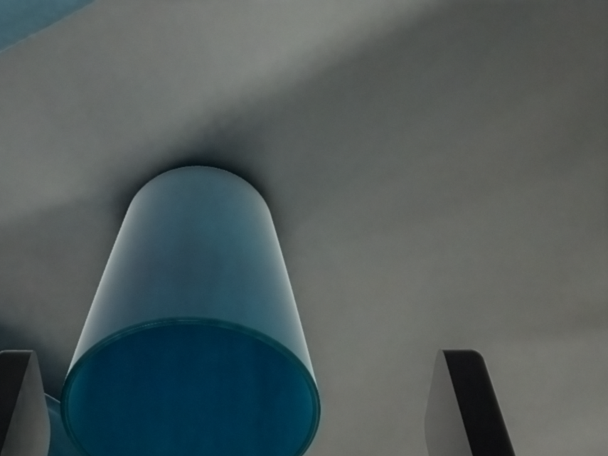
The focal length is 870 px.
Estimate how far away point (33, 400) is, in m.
0.135
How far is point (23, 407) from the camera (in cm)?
12.9
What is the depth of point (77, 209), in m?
0.178
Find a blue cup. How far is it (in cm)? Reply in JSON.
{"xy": [154, 348], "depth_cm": 17.1}
